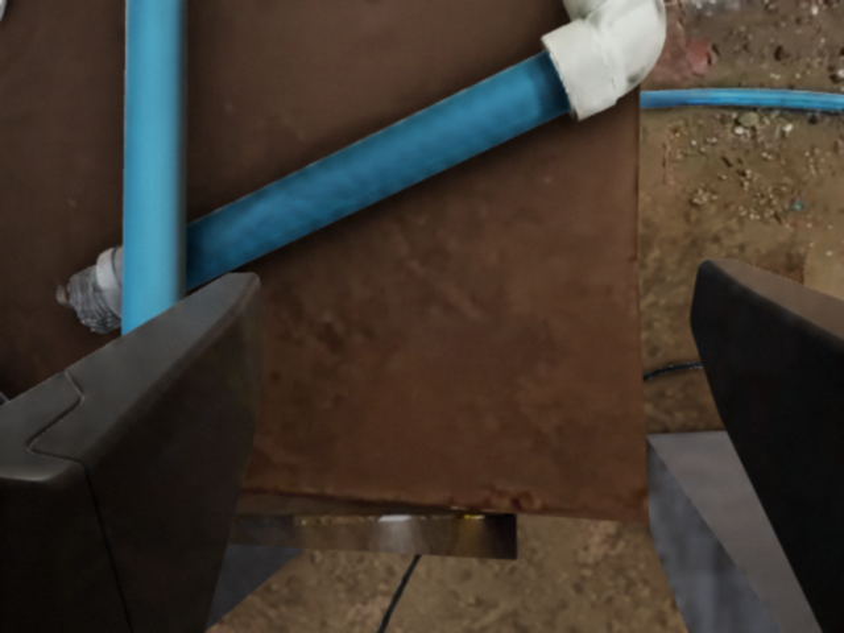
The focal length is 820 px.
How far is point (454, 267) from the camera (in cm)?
29.6
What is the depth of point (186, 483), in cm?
8.0
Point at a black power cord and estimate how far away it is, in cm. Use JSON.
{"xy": [381, 628], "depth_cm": 78.7}
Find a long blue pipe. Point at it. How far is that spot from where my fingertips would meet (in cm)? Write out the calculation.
Where the fingertips would meet: at (479, 303), depth ≈ 11.2 cm
Long blue pipe: at (162, 110), depth ≈ 27.5 cm
Forward = object depth - fingertip depth = 27.5 - 11.2 = 16.3 cm
Right of the fingertips ≈ -9.4 cm
Down from the fingertips ≈ -6.7 cm
Straight-line distance = √(forward² + right² + down²) = √(16.3² + (-9.4)² + (-6.7)²) = 20.0 cm
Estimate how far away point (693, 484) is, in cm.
75.9
